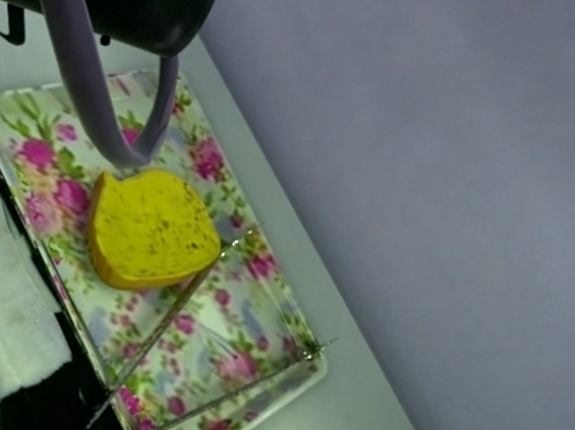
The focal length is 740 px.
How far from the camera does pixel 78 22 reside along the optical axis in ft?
0.446

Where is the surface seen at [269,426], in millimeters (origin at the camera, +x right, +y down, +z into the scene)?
(-15, 172, 594)

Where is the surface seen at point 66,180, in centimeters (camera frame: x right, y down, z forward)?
(-16.5, -2.6, 54.4)

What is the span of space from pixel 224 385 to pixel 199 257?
0.338ft

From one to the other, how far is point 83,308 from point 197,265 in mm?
96

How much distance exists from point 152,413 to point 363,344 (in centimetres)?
26.4

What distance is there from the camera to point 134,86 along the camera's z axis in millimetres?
625

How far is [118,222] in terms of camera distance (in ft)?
1.730

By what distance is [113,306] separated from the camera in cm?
52.9

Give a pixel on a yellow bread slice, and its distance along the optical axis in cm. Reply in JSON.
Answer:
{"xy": [140, 238], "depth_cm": 53.6}

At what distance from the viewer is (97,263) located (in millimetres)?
519

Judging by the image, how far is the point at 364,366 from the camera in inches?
27.81

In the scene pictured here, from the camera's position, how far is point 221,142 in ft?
2.256

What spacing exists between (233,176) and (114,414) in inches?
9.80

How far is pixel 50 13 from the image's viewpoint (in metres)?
0.135
